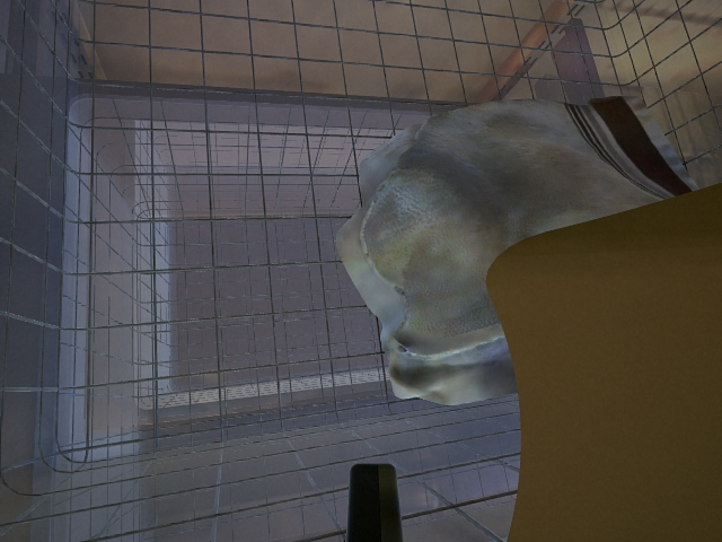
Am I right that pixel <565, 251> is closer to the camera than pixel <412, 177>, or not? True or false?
True.

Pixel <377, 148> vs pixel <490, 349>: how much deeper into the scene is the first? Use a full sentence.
Along the depth axis, pixel <377, 148> lies beyond pixel <490, 349> by 2.4 in.

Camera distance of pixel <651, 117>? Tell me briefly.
Pixel <651, 117> is at a depth of 15.3 in.

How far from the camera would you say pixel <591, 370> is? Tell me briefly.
Pixel <591, 370> has a depth from the camera of 0.7 in.

